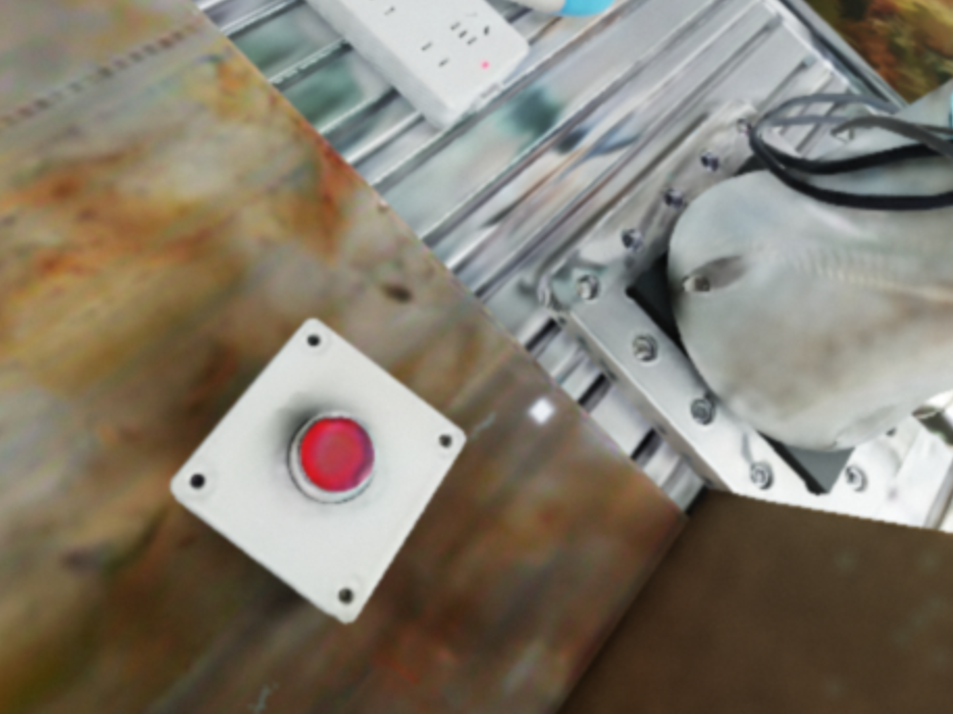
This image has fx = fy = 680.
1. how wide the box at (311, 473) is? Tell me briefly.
To fit around the box at (311, 473), the fingers should spread 72 millimeters.
